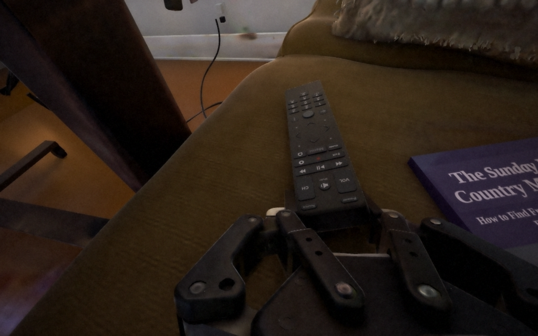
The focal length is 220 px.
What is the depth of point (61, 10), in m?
0.166
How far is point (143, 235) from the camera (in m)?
0.174
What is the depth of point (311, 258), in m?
0.082
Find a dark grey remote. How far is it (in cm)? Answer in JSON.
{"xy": [320, 195], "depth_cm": 14.4}
